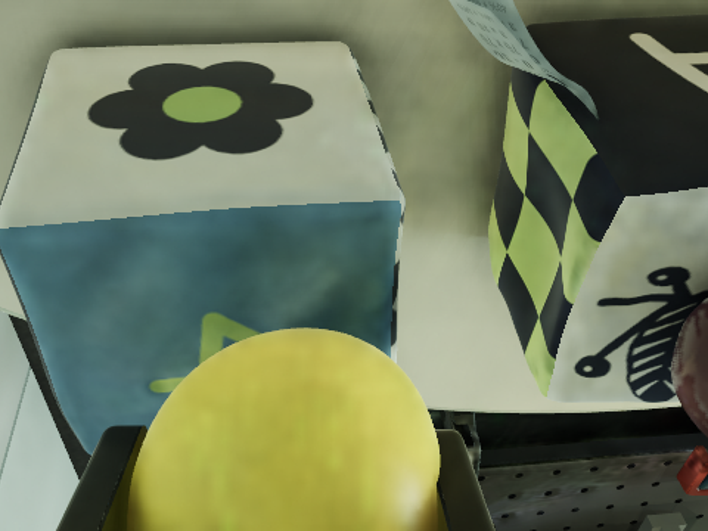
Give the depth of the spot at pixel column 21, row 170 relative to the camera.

about 13.2 centimeters

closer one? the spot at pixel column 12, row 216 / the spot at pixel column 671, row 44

the spot at pixel column 12, row 216

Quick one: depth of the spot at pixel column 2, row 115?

about 18.9 centimeters

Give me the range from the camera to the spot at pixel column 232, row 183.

about 12.9 centimeters

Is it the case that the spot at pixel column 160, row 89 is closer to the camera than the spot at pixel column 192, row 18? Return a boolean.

true

